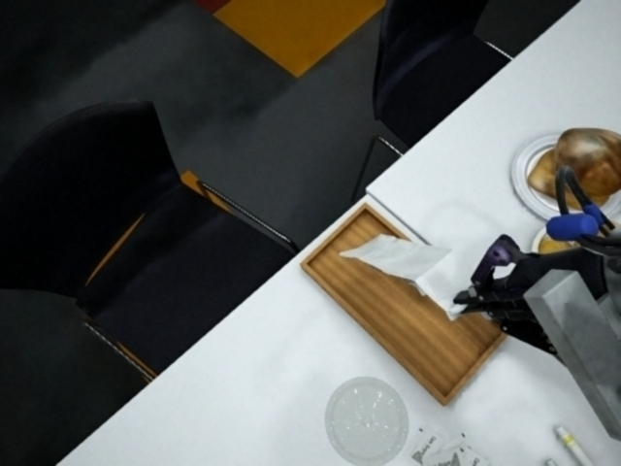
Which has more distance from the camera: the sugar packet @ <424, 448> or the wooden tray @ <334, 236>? Farther: the wooden tray
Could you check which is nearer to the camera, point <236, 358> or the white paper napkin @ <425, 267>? That would be the white paper napkin @ <425, 267>.
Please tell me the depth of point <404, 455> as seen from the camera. Maybe 62.4 cm.
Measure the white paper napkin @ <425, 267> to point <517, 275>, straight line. Straight line: 13.0 cm.
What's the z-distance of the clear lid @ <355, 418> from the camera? Estimated at 61.6 cm.
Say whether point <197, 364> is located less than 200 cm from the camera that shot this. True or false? true
